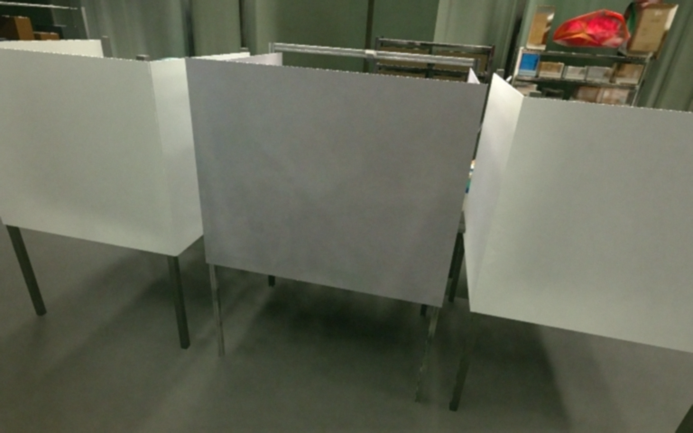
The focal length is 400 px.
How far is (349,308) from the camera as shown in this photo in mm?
2948

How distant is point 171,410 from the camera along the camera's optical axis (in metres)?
2.090

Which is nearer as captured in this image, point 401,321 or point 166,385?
point 166,385

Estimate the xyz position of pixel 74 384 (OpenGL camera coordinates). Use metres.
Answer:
(-1.509, -0.934, -2.197)

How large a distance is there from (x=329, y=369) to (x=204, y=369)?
744 mm

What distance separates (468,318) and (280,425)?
1554 millimetres

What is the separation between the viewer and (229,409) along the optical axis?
2116 millimetres

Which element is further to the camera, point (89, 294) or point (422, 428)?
point (89, 294)

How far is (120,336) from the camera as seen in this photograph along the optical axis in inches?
100.34

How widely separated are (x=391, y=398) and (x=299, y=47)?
222.1 cm

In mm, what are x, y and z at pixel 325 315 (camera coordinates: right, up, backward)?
(-153, -713, -2858)

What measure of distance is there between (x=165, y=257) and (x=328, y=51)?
2194 mm

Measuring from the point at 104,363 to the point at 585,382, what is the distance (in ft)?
9.539

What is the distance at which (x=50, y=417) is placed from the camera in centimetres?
201.5

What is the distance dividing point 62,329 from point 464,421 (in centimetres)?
254.0

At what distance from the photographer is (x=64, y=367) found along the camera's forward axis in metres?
2.298

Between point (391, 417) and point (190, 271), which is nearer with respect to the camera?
point (391, 417)

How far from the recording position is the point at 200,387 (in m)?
2.234

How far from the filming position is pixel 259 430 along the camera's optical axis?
202.0 cm

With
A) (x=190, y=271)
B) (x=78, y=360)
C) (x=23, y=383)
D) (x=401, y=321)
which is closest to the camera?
(x=23, y=383)

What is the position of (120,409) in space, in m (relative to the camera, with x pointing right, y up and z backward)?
(-1.185, -1.014, -2.076)

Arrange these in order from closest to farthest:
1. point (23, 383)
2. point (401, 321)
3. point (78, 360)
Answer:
point (23, 383)
point (78, 360)
point (401, 321)

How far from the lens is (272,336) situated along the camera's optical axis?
262.7cm
